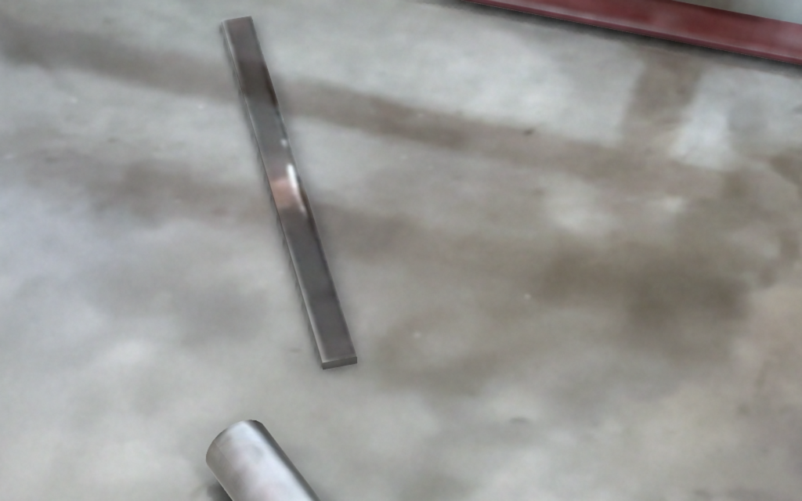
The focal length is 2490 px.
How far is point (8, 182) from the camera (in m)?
1.291
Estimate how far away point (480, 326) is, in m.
1.211
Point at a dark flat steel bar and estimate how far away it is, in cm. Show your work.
Pixel: (249, 47)
Opposite edges: (271, 197), (304, 187)
Size in the image = √((304 - 271)² + (197 - 187)²) = 34 px
Physical size ≈ 1.8 cm
Depth = focal length · physical size / size in the image = 2490 · 1.8 / 34 = 131.8 cm
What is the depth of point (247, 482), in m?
1.107
